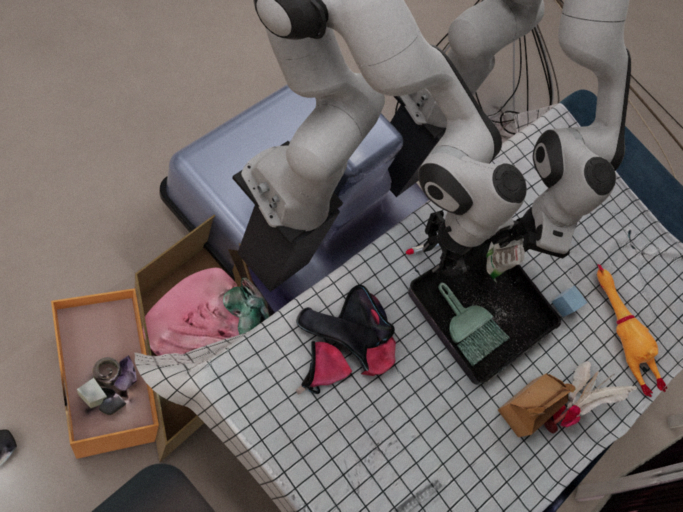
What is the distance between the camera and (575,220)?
141.9 centimetres

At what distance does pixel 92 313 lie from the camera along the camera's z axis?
1.94m

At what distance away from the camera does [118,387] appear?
183.7 cm

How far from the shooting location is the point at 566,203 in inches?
54.07

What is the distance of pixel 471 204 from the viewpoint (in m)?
1.24

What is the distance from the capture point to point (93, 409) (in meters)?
1.85

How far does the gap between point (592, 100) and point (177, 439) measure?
1.48 metres

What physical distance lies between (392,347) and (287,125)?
0.89m

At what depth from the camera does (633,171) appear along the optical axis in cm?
201.9

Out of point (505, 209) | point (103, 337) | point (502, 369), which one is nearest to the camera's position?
point (505, 209)

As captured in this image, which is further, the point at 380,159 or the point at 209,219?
the point at 209,219

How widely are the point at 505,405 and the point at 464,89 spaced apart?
72.2 centimetres

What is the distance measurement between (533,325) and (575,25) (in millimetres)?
735

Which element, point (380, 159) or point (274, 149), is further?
point (380, 159)

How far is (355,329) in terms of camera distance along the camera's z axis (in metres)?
1.58

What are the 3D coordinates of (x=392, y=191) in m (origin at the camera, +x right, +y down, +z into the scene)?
(0.152, -0.194, 2.173)

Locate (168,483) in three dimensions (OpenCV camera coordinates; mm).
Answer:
(-383, 504, 1610)
